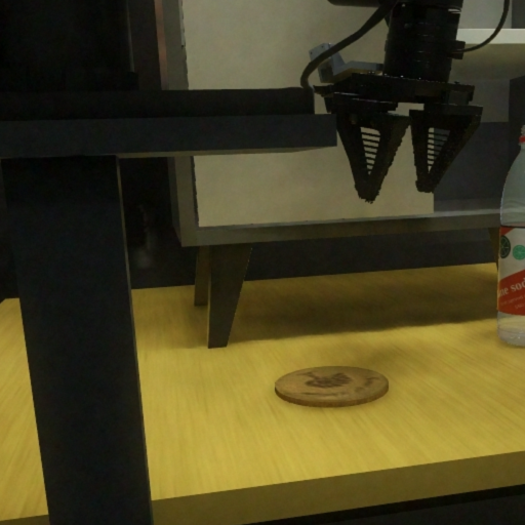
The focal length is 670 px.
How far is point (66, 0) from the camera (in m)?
0.239
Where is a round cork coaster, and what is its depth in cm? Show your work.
Location: (334, 386)
Endpoints: (274, 387), (388, 387)
Size in the image = 388 - 274 = 114 px
Physical size ≈ 10.0 cm
Distance = focal length · physical size / size in the image = 670 · 10.0 / 114 = 58.8 cm
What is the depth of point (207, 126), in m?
0.249
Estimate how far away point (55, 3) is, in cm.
23.7
